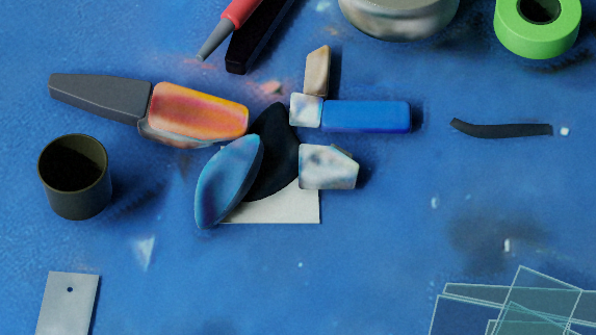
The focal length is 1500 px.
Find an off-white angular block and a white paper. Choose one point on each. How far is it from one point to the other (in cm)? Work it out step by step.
Off-white angular block: pixel (315, 173), depth ≈ 116.2 cm
White paper: pixel (306, 207), depth ≈ 115.5 cm
Gap in the image plane ≈ 2.7 cm
Depth gap = 116.2 - 115.5 = 0.7 cm
Distance = √(gap in the image plane² + depth gap²) = √(2.7² + 0.7²) = 2.8 cm
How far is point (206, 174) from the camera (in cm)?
114.9
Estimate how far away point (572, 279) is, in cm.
111.6
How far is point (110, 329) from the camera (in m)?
1.098
